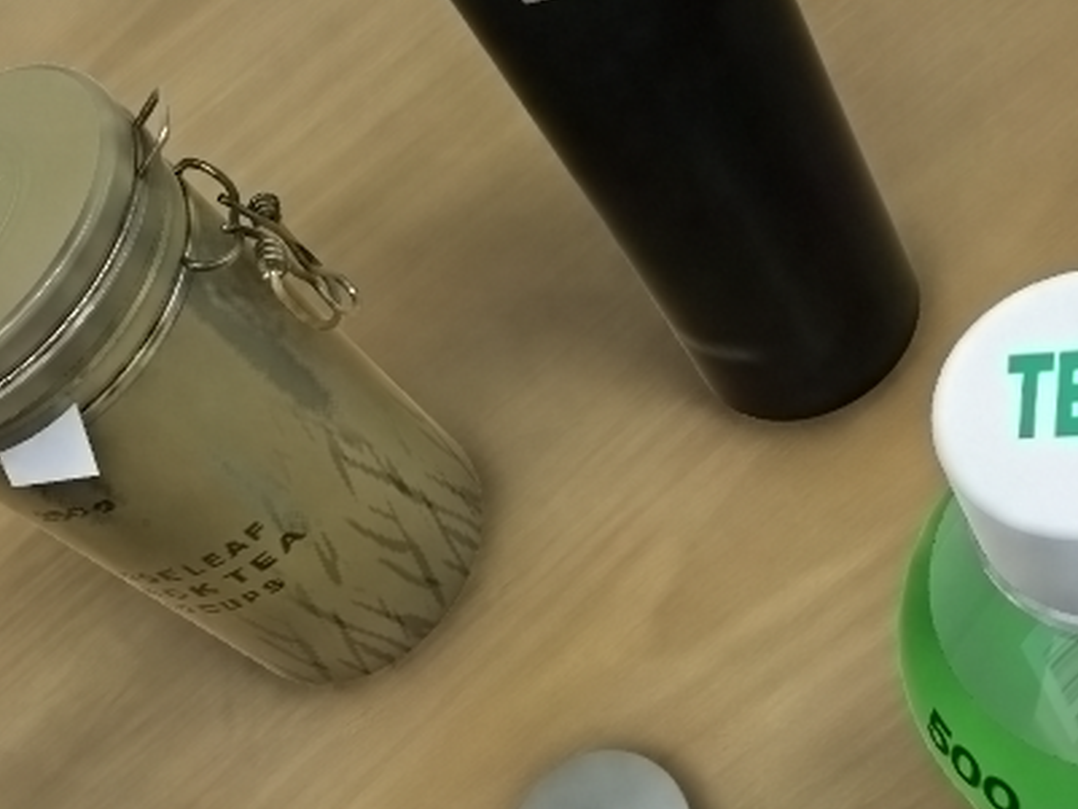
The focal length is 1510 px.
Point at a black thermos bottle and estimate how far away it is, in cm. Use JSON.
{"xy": [668, 103], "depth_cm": 31.0}
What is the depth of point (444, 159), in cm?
52.7
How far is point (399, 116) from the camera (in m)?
0.55
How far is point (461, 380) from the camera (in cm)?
47.3
